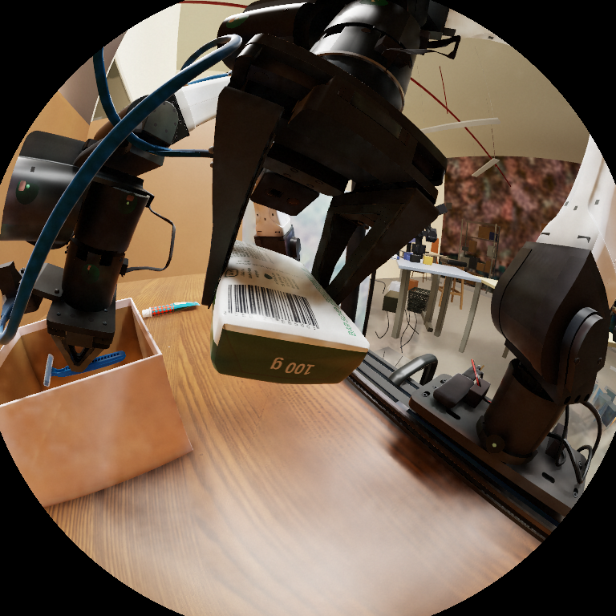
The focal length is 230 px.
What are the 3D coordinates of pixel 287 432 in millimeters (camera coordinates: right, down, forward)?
(-20, 121, 199)

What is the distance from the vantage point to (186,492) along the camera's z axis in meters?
0.119

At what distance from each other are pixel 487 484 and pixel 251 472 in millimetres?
198

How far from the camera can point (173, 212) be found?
2.587 ft

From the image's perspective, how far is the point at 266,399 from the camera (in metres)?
0.243

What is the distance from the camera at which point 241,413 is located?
218 millimetres

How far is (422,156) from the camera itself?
0.256 ft

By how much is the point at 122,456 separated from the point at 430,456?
0.869ft

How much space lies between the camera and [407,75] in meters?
0.063

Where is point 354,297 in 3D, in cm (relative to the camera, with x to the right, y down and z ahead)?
(6.3, -1.4, 30.4)

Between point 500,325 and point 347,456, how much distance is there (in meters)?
0.164

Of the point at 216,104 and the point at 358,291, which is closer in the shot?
the point at 216,104

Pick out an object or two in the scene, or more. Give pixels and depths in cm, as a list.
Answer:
- blue razor [62, 373]: 14.2 cm

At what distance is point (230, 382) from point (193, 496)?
0.158 meters

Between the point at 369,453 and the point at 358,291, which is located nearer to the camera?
the point at 369,453

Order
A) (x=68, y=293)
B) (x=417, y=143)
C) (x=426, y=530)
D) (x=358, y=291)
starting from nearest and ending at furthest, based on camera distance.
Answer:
(x=417, y=143) < (x=426, y=530) < (x=68, y=293) < (x=358, y=291)

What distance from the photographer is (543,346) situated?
0.068 metres

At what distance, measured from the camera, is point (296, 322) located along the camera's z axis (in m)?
0.064
